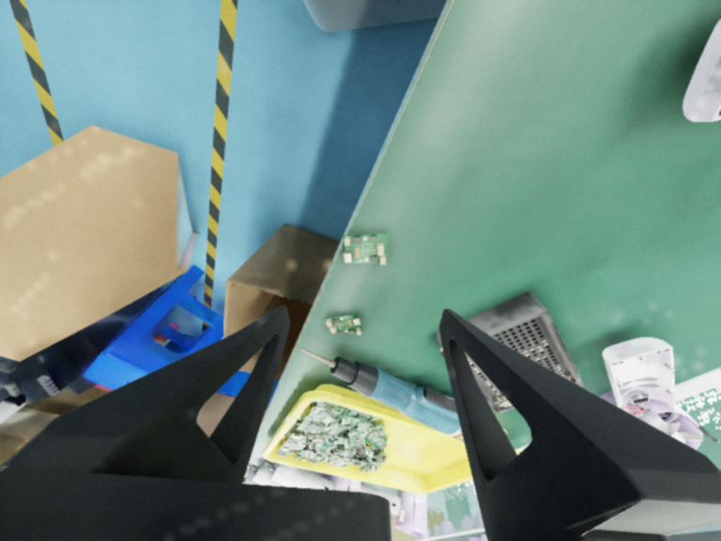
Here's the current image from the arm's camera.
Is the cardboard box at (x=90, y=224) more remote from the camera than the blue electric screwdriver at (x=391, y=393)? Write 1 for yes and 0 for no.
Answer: 1
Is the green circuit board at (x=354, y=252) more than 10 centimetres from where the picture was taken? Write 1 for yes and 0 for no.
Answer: 1
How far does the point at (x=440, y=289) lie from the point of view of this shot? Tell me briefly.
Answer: The range from the camera to the point at (x=440, y=289) is 17.7 centimetres.
